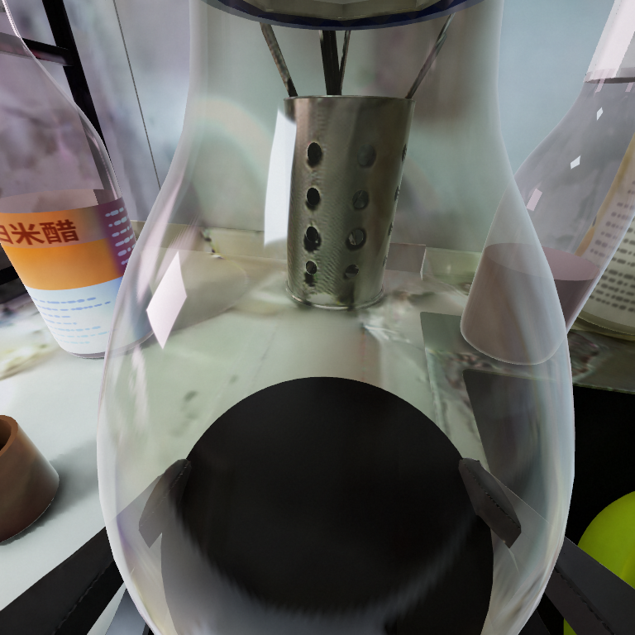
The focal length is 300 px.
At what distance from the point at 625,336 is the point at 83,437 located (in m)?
0.395

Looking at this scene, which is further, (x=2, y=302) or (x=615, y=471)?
(x=2, y=302)

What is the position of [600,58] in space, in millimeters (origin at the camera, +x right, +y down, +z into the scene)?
(138, -126, 146)

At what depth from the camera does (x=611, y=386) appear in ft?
0.659

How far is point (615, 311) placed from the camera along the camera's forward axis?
0.804 ft

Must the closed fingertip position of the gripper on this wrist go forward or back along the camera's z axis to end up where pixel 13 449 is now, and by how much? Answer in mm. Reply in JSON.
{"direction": "forward", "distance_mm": 22}

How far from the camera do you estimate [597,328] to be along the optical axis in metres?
0.263

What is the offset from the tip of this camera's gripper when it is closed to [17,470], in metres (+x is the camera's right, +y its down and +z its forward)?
(-0.119, 0.011, 0.024)

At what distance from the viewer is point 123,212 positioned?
19.6 cm

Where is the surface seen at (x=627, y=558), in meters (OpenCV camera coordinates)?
(0.190, 0.148, 0.184)

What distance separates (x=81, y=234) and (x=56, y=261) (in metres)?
0.021

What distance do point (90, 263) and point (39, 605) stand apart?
7.09 inches

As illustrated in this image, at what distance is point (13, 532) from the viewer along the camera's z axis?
121mm

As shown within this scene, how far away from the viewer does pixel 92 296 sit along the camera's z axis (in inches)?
7.48

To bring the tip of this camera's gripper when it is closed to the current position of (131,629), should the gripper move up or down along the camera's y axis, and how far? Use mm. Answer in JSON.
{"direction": "down", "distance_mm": 24}

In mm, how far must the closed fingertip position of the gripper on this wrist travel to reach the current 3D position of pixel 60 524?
124

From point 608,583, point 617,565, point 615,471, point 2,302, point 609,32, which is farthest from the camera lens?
point 2,302

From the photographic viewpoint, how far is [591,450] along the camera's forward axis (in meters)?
0.225

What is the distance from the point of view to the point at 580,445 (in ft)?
0.739

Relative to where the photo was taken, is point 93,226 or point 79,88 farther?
point 79,88

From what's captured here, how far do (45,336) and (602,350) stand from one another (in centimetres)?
43.7

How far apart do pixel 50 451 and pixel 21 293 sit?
0.227m

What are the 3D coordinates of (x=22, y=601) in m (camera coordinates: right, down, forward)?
(-0.049, 0.047, 0.049)

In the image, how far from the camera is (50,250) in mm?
169

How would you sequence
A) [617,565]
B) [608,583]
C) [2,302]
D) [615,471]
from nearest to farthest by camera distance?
[608,583], [617,565], [615,471], [2,302]

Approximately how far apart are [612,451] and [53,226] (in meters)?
0.395

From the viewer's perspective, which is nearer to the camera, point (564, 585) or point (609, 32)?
point (564, 585)
